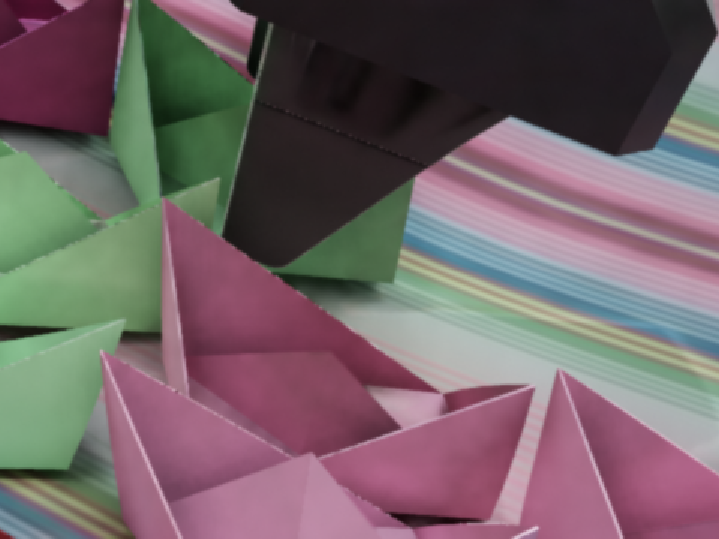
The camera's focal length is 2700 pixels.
**Between the surface at (258,399) and the surface at (27,252), what's the distance in mm? Return JSON.**
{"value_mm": 50}

**Say the depth of the surface at (619,240). Use mm. Return JSON.**
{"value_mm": 459}

**Work out which of the surface at (29,38) and the surface at (655,23) is closer to the camera. Return JSON.**
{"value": "surface at (655,23)"}

**distance from camera to the surface at (222,169) in mm? Return JSON.**
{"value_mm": 449}

